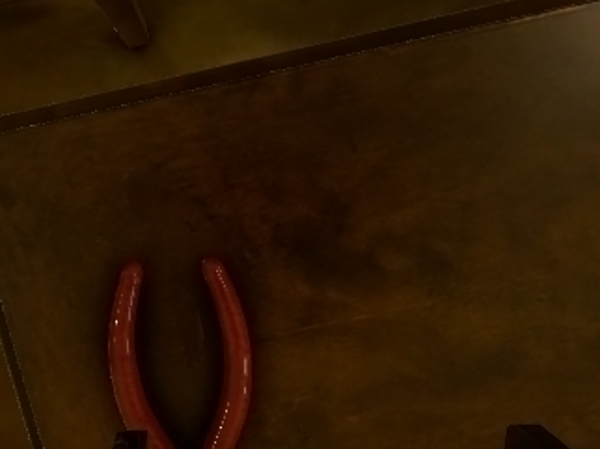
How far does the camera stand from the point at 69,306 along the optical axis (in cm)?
23.5

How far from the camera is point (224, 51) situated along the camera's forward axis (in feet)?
3.287

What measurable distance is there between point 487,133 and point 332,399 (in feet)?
0.335

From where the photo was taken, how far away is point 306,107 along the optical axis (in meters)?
0.239

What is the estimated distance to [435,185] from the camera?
248 millimetres

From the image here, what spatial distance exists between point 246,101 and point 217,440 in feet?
0.373

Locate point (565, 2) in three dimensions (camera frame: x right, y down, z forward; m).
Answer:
(0.082, -0.068, 0.259)

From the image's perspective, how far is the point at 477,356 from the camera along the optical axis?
0.258 m

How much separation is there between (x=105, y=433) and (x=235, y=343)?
6.1cm

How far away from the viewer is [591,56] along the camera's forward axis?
251 millimetres

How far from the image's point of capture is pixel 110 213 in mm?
233

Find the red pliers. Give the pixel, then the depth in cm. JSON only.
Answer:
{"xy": [233, 390], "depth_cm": 23.5}

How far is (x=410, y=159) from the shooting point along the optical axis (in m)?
0.246

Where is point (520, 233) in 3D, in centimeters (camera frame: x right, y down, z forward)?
(7.2, 0.5, 25.4)
